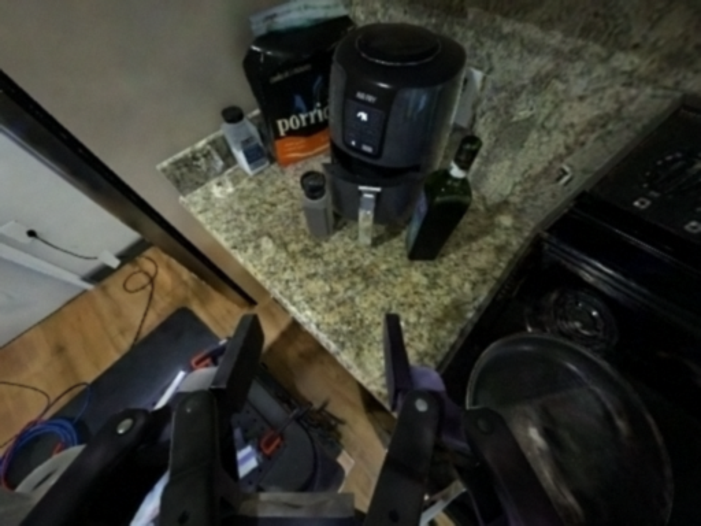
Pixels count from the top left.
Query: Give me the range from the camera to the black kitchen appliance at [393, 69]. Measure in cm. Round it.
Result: 42 cm.
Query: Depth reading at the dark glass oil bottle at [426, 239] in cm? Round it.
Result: 52 cm.
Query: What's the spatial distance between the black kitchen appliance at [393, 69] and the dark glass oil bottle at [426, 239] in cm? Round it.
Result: 31 cm.
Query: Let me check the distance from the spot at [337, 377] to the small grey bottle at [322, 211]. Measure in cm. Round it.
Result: 107 cm.
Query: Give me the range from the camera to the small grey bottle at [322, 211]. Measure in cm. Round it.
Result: 55 cm.
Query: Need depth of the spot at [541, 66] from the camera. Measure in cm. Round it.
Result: 45 cm.
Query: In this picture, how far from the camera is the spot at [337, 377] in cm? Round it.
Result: 133 cm.
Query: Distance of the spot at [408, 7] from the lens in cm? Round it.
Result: 53 cm.
